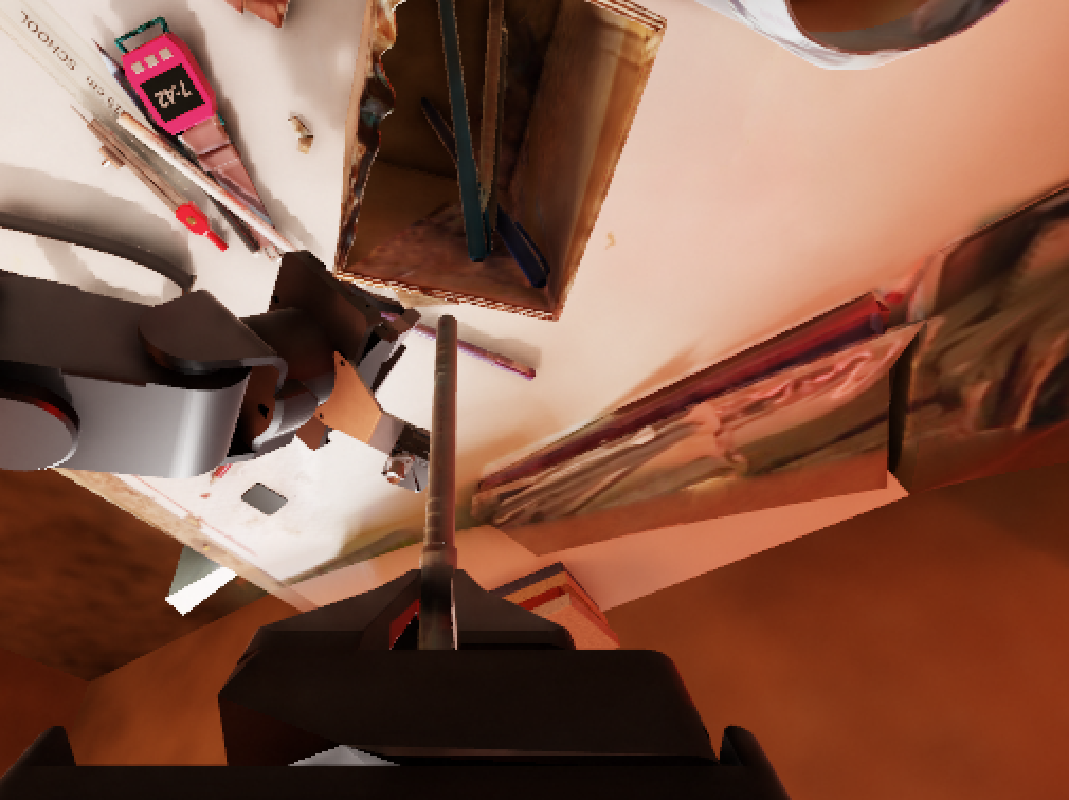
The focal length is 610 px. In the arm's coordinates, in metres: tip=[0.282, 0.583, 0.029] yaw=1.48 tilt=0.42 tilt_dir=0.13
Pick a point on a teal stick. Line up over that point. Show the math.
Teal stick: pixel (477, 240)
Going straight down, the gripper lands at: (437, 574)
Error right in the image ≈ 0.032 m
Error up in the image ≈ 0.017 m
Image right, in the arm's axes = (cos(yaw), sin(yaw)) = (cos(1.48), sin(1.48)) = (0.091, 0.996)
Image up, in the arm's axes = (-sin(yaw), cos(yaw)) = (-0.996, 0.091)
Move = error right * image right + error up * image up = 0.032 * (0.091, 0.996) + 0.017 * (-0.996, 0.091) = (-0.014, 0.033) m
Goal = tip + move = (0.282, 0.583) + (-0.014, 0.033) = (0.268, 0.616) m
Length of the move = sqrt((-0.014)^2 + 0.033^2) = 0.036 m
Lined up already (within 0.02 m)? 0.036 >= 0.02, so no
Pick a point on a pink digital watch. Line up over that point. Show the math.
Pink digital watch: pixel (178, 75)
Going straight down, the gripper lands at: (437, 574)
Error right in the image ≈ -0.126 m
Error up in the image ≈ 0.069 m
Image right, in the arm's axes = (cos(yaw), sin(yaw)) = (cos(1.48), sin(1.48)) = (0.091, 0.996)
Image up, in the arm's axes = (-sin(yaw), cos(yaw)) = (-0.996, 0.091)
Move = error right * image right + error up * image up = -0.126 * (0.091, 0.996) + 0.069 * (-0.996, 0.091) = (-0.080, -0.119) m
Goal = tip + move = (0.282, 0.583) + (-0.080, -0.119) = (0.202, 0.464) m
Length of the move = sqrt((-0.080)^2 + (-0.119)^2) = 0.143 m
Lined up already (within 0.02 m)? 0.143 >= 0.02, so no
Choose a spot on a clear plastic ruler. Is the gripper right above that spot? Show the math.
Clear plastic ruler: pixel (32, 26)
Going straight down, the gripper lands at: (437, 574)
Error right in the image ≈ -0.199 m
Error up in the image ≈ 0.090 m
Image right, in the arm's axes = (cos(yaw), sin(yaw)) = (cos(1.48), sin(1.48)) = (0.091, 0.996)
Image up, in the arm's axes = (-sin(yaw), cos(yaw)) = (-0.996, 0.091)
Move = error right * image right + error up * image up = -0.199 * (0.091, 0.996) + 0.090 * (-0.996, 0.091) = (-0.108, -0.190) m
Goal = tip + move = (0.282, 0.583) + (-0.108, -0.190) = (0.174, 0.393) m
Length of the move = sqrt((-0.108)^2 + (-0.190)^2) = 0.219 m
Lined up (within 0.02 m)? 0.219 >= 0.02, so no
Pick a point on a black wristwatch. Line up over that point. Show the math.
Black wristwatch: pixel (62, 233)
Going straight down, the gripper lands at: (437, 574)
Error right in the image ≈ -0.228 m
Error up in the image ≈ -0.017 m (as if seen from straight overhead; perspective puts the point's pixel above the landing spot)
Image right, in the arm's axes = (cos(yaw), sin(yaw)) = (cos(1.48), sin(1.48)) = (0.091, 0.996)
Image up, in the arm's axes = (-sin(yaw), cos(yaw)) = (-0.996, 0.091)
Move = error right * image right + error up * image up = -0.228 * (0.091, 0.996) + (-0.017) * (-0.996, 0.091) = (-0.004, -0.229) m
Goal = tip + move = (0.282, 0.583) + (-0.004, -0.229) = (0.278, 0.354) m
Length of the move = sqrt((-0.004)^2 + (-0.229)^2) = 0.229 m
Lined up already (within 0.02 m)? 0.229 >= 0.02, so no
